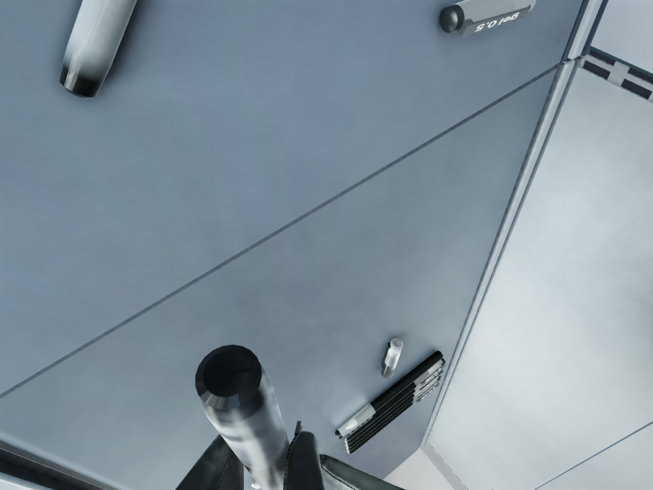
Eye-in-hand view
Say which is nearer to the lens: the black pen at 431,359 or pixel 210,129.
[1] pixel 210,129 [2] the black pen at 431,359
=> 1
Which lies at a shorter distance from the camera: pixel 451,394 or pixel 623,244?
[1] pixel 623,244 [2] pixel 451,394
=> 1
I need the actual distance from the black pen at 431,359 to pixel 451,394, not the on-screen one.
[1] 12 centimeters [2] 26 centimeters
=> 2
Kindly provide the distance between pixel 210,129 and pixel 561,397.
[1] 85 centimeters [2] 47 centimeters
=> 2
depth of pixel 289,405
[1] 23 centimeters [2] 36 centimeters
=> 2
